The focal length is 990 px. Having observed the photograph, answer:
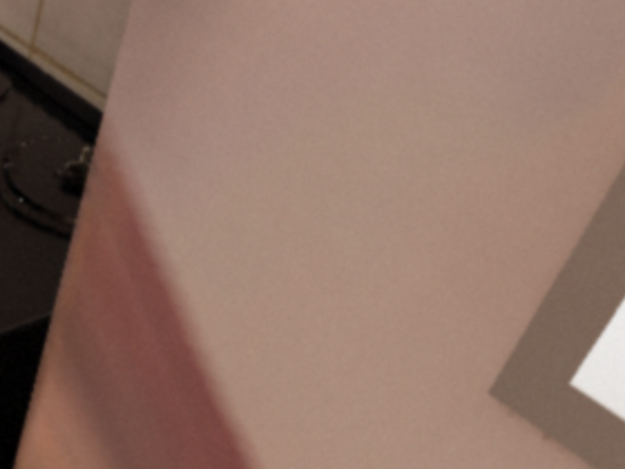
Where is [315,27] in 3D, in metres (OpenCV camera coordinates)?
(0.000, -0.072, 0.353)

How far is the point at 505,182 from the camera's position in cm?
32.7

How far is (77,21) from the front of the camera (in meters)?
1.06

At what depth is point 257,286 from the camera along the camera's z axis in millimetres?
393

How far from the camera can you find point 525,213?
0.33 m

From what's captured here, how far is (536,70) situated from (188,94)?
0.456 feet

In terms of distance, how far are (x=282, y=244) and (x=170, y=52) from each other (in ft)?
0.29

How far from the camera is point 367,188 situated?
35.5 cm

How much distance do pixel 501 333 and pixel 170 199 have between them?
147 millimetres

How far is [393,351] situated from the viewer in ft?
1.19

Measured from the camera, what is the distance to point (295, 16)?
1.169 feet

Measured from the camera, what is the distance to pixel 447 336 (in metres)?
0.35

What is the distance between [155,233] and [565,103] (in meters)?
0.18

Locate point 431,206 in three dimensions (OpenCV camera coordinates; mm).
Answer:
(39, -9, 343)

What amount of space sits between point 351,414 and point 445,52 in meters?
0.14

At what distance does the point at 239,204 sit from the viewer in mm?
389

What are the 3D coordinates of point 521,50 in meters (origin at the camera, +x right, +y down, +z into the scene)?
(0.061, -0.055, 0.315)
